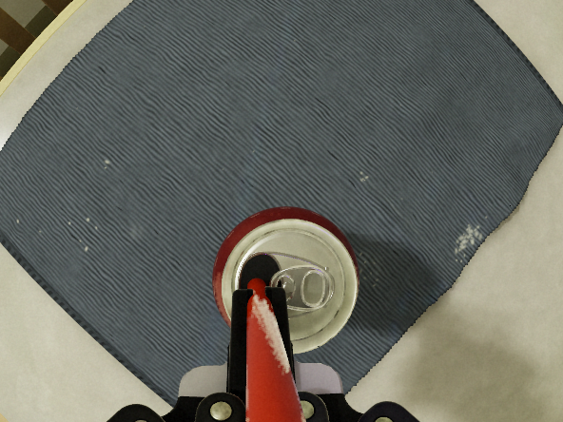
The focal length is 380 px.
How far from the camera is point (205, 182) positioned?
25.9 cm

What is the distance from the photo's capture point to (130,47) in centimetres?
25.8

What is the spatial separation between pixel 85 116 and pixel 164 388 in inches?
8.43

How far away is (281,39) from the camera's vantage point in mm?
267

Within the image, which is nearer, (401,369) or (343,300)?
(343,300)

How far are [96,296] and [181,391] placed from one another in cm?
19.8

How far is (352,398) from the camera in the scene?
265mm

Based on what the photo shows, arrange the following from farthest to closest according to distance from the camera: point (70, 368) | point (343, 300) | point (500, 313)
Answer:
point (500, 313), point (70, 368), point (343, 300)

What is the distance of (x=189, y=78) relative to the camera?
10.25 inches

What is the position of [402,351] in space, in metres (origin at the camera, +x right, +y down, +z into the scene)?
(0.096, 0.106, 0.270)

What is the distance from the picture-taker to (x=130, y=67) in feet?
0.843

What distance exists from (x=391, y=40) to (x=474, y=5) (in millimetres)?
105

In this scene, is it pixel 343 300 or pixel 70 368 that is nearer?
pixel 343 300

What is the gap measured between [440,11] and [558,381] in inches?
14.37

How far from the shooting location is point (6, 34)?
0.303 metres

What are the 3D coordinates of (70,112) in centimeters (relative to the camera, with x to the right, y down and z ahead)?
(-15.7, -8.0, 25.2)

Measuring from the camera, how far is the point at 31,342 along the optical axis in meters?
0.244

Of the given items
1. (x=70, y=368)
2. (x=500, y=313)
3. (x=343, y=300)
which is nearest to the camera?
(x=343, y=300)

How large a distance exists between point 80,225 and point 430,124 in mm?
271

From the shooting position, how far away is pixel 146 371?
9.83 inches

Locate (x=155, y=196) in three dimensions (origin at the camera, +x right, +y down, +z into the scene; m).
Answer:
(-0.088, -0.012, 0.255)

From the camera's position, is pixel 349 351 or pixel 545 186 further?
pixel 545 186

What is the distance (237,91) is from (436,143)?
153 millimetres
